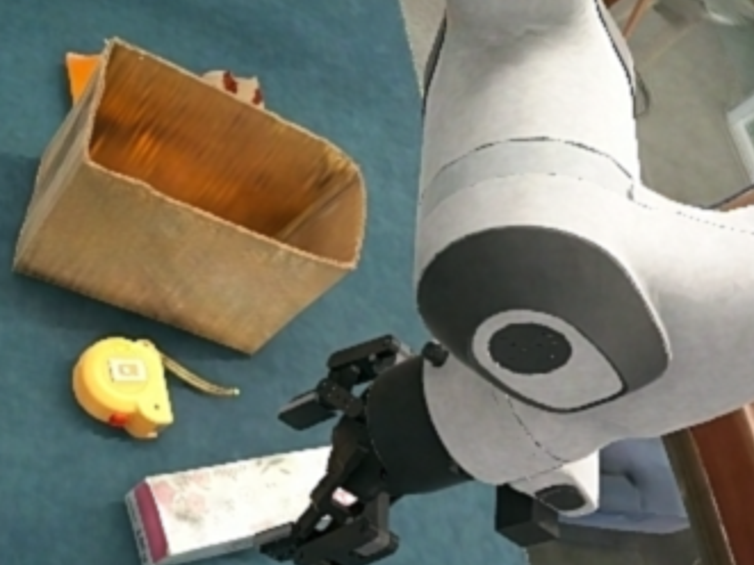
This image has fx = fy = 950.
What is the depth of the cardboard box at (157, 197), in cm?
77.4
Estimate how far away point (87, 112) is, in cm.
69.3
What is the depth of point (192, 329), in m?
0.826
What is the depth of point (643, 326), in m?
0.372
